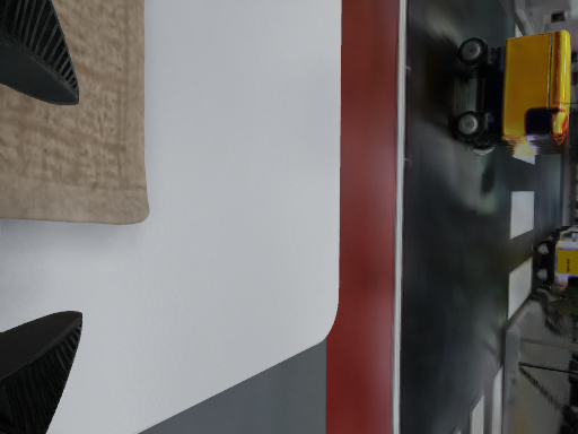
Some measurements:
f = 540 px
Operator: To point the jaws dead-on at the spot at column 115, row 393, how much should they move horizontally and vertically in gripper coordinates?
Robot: You'd move 2.3 cm left and 9.8 cm down.
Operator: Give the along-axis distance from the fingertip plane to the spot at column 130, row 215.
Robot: 6.7 cm ahead.
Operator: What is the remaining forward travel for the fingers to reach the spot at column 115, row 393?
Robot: Around 8.2 cm forward.
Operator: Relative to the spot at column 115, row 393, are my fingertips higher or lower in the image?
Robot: In the image, the fingertips appear higher than the spot at column 115, row 393.
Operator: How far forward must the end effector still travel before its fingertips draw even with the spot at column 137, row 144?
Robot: Approx. 7.8 cm.
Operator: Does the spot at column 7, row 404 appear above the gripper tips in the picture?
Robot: No.
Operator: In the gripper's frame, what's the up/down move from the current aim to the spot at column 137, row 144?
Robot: Just 3.4 cm up.
